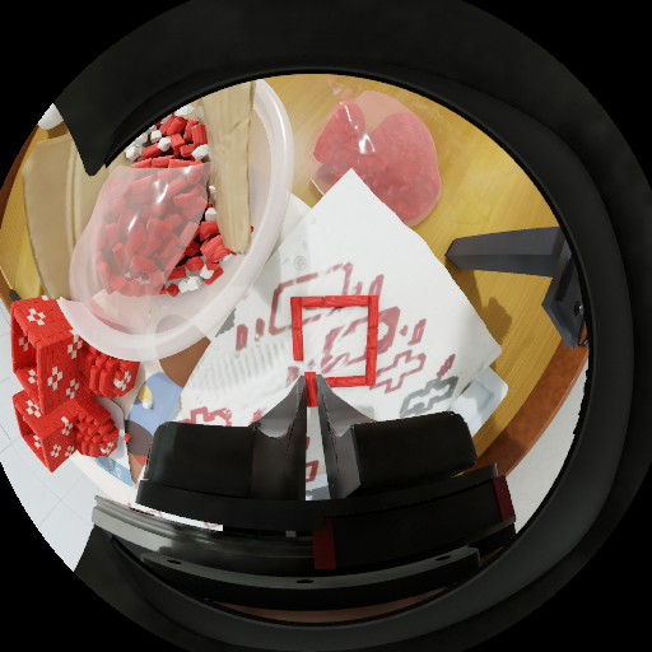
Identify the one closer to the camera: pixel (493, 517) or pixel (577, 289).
pixel (493, 517)
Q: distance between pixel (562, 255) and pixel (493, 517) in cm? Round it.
30cm
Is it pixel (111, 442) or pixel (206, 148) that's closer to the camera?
pixel (206, 148)
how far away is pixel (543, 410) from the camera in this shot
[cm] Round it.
54cm
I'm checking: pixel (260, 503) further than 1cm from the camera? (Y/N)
Y
